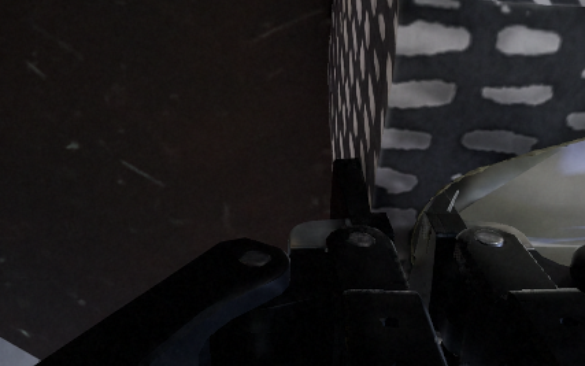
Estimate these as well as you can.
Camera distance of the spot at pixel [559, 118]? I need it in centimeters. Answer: I'd say 12.6 centimeters.
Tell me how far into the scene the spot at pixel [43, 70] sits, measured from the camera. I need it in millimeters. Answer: Somewhere near 290 millimeters.
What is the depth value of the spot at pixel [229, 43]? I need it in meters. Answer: I'd say 0.278 meters.
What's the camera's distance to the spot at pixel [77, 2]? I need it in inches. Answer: It's about 10.6 inches away.
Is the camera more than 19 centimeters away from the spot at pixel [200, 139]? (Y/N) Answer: Y
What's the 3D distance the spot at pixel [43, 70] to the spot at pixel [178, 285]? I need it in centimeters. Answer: About 20.3 centimeters.
